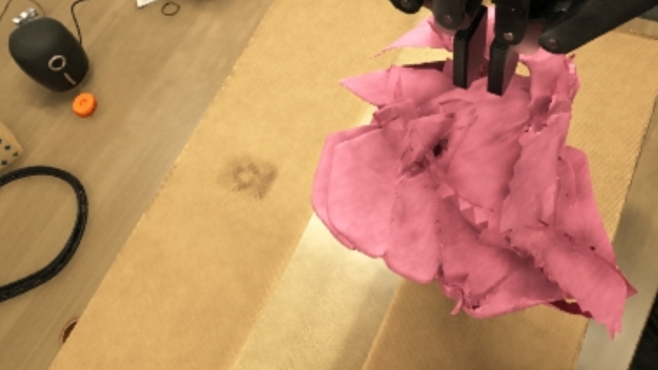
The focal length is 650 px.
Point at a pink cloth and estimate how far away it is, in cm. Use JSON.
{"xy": [478, 164], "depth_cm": 31.6}
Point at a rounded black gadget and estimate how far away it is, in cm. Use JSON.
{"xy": [58, 73], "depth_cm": 96.4}
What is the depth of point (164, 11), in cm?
105.3
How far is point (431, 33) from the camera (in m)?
0.352
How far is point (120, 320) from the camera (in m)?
0.509
